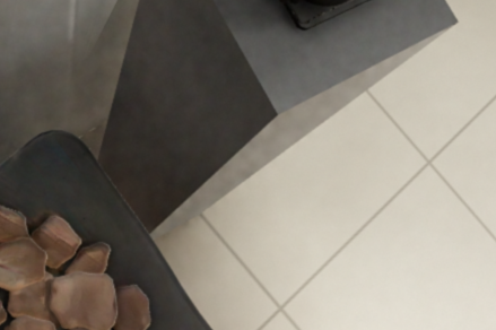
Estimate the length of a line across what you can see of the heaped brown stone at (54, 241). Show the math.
Real size ≈ 3.3 cm
Opposite edges: (41, 225), (69, 258)
Size in the image = √((69 - 41)² + (258 - 225)²) = 43 px
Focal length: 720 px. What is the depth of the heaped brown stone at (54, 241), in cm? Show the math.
Depth = focal length × real size / size in the image = 720 × 3.3 / 43 = 55.3 cm
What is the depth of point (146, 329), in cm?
54.8
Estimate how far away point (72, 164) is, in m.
0.565
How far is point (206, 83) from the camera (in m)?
0.500
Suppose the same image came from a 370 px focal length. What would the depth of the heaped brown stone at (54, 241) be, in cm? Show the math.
Depth = focal length × real size / size in the image = 370 × 3.3 / 43 = 28.4 cm
